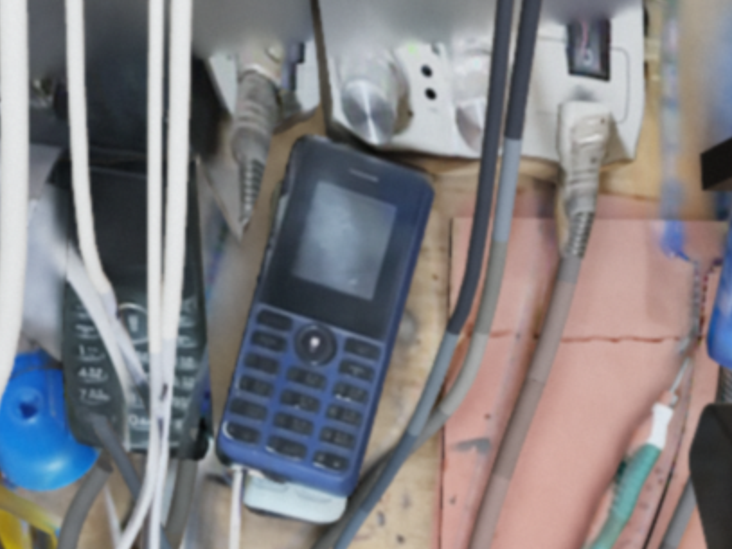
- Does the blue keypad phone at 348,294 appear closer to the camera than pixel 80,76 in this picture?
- Nope
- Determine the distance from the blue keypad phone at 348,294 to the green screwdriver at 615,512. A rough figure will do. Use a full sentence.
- The actual distance between the blue keypad phone at 348,294 and the green screwdriver at 615,512 is close to 12 cm.
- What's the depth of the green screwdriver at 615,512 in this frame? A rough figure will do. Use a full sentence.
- The distance between the camera and the green screwdriver at 615,512 comes out to 39 cm.
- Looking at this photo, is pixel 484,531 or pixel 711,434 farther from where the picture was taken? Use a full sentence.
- As for pixel 484,531 and pixel 711,434, the farther away is pixel 484,531.
